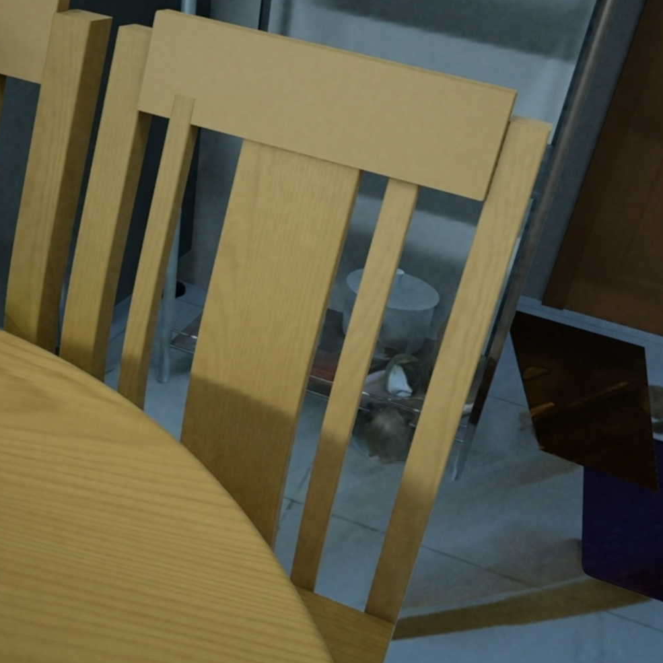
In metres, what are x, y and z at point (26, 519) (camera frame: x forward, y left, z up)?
(0.338, 0.137, -0.085)

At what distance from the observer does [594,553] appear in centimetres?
148.7

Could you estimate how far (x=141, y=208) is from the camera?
5.739 ft

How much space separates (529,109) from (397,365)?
0.653m

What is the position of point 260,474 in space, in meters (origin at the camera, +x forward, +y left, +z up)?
(0.700, 0.066, -0.134)

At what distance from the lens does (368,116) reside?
612 millimetres

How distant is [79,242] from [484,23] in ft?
4.135

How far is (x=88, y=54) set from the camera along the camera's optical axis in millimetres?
671

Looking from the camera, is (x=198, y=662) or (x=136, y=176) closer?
(x=198, y=662)

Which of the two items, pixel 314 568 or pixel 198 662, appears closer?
pixel 198 662

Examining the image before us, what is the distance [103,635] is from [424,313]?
148.8 centimetres

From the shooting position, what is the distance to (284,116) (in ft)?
2.063

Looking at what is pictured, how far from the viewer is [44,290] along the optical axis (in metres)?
0.713

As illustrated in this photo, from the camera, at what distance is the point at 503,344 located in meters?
1.447

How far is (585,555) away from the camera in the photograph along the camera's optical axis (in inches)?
58.17

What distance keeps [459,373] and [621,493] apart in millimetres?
1215

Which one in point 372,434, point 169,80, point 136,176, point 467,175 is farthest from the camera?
point 372,434
